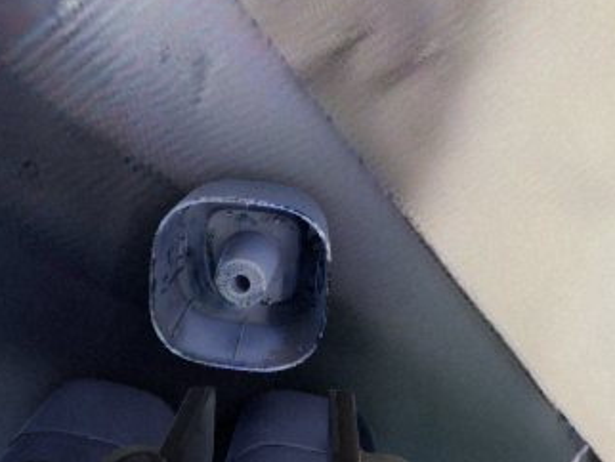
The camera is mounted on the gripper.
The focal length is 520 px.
> What planar move lines the claw up with the blue-grey housing at (x=207, y=258), no forward motion in centimeters?
left: 4.4 centimeters and up: 2.3 centimeters
> Find how much the surface at (x=18, y=186) is above or below the end effector axis, per the wrist camera. Answer in centimeters.
up: 6.1 centimeters
> To get my fingers lined up with the surface at (x=50, y=233), which way and how far do I move sideways in centimeters?
left: 13.0 centimeters
